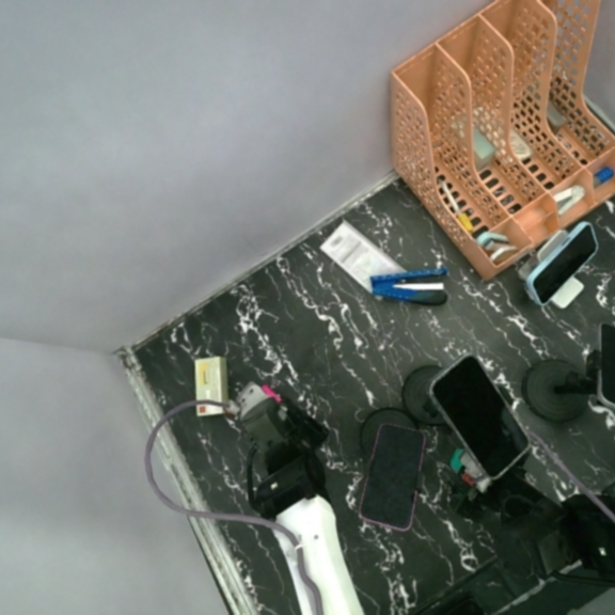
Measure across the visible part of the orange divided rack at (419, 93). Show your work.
Physical size ≈ 42.3 cm
Endpoints: (458, 25), (585, 214)
Size in the image = √((585 − 458)² + (214 − 25)²) = 228 px
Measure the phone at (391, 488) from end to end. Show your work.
Physical size ≈ 14.6 cm
Endpoints: (382, 526), (406, 428)
Size in the image = √((406 − 382)² + (526 − 428)²) = 101 px
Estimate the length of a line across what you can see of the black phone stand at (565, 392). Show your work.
Physical size ≈ 10.8 cm
Endpoints: (558, 359), (571, 420)
Size in the image = √((571 − 558)² + (420 − 359)²) = 62 px
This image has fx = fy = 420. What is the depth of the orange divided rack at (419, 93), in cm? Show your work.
Distance = focal length × physical size / size in the image = 420 × 42.3 / 228 = 77.9 cm
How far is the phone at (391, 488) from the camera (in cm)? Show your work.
Distance = focal length × physical size / size in the image = 420 × 14.6 / 101 = 60.7 cm
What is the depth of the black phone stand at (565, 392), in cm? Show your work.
Distance = focal length × physical size / size in the image = 420 × 10.8 / 62 = 73.2 cm
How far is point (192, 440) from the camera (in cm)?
85.5
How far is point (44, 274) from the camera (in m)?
0.604
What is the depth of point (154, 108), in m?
0.474
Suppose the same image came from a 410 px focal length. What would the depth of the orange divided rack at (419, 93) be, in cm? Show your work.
Distance = focal length × physical size / size in the image = 410 × 42.3 / 228 = 76.1 cm
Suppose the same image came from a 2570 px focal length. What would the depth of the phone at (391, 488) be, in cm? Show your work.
Distance = focal length × physical size / size in the image = 2570 × 14.6 / 101 = 371.5 cm
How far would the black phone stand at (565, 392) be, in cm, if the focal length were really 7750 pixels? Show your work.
Distance = focal length × physical size / size in the image = 7750 × 10.8 / 62 = 1350.0 cm
